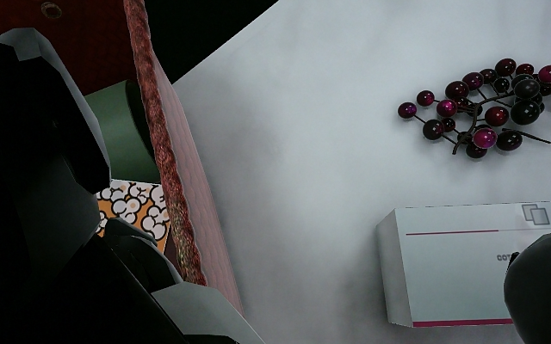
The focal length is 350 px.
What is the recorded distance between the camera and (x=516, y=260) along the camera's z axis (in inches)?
3.12

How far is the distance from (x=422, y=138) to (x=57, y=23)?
32.3 cm

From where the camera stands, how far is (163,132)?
16.8 centimetres

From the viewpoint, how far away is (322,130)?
34.7cm

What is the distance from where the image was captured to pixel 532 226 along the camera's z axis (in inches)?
9.62

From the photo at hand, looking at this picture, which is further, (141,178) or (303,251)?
(303,251)

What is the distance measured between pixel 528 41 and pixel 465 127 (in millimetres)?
128

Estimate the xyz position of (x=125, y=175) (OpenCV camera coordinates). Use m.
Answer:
(-0.115, 0.002, 0.271)

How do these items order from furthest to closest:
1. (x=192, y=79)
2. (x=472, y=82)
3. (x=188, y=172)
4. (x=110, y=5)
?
1. (x=192, y=79)
2. (x=472, y=82)
3. (x=110, y=5)
4. (x=188, y=172)

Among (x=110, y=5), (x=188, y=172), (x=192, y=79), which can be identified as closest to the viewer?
(x=188, y=172)

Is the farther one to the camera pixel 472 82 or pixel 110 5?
pixel 472 82

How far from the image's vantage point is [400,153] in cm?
33.5

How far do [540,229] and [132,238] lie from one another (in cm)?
29.0

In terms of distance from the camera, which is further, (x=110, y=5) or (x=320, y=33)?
(x=320, y=33)

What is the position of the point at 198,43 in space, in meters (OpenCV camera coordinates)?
(-0.159, -0.266, 0.732)

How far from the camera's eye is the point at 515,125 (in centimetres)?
33.9

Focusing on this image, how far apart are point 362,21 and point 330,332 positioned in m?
0.318

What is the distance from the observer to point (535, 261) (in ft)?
0.238

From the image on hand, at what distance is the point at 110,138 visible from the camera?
0.842 feet

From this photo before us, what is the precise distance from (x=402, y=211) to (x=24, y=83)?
25.8 centimetres

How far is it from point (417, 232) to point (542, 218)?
0.088 metres

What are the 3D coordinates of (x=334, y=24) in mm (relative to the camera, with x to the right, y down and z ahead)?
(65, -163, 391)

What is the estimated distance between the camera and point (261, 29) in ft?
1.291
